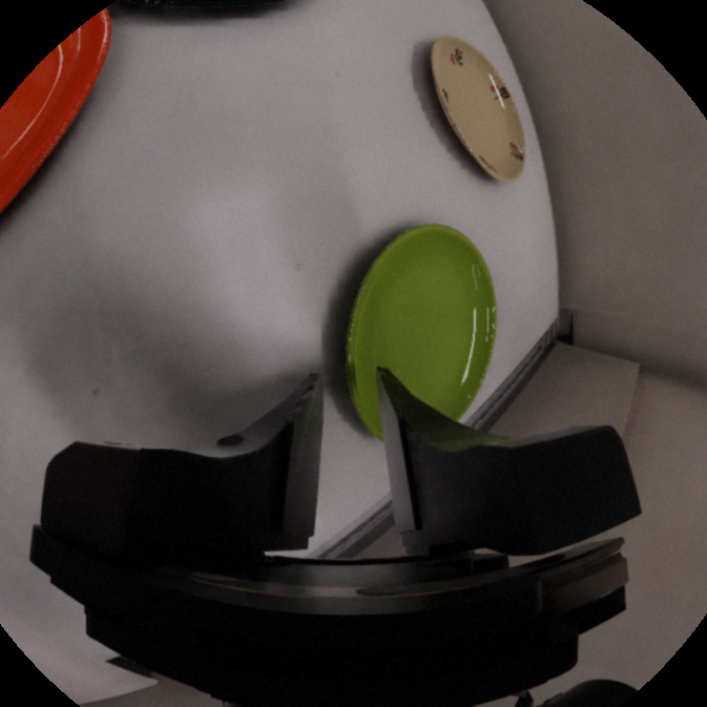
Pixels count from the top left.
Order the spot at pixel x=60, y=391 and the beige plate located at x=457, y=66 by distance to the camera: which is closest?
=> The spot at pixel x=60, y=391
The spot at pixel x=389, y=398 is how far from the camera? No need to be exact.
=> 10cm
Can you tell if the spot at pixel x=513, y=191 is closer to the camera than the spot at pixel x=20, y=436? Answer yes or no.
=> No
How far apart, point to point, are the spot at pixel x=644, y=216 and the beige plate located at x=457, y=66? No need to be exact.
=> 31cm
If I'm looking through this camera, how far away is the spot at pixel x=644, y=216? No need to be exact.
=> 24cm
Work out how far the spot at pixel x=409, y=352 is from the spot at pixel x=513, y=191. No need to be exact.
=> 22cm
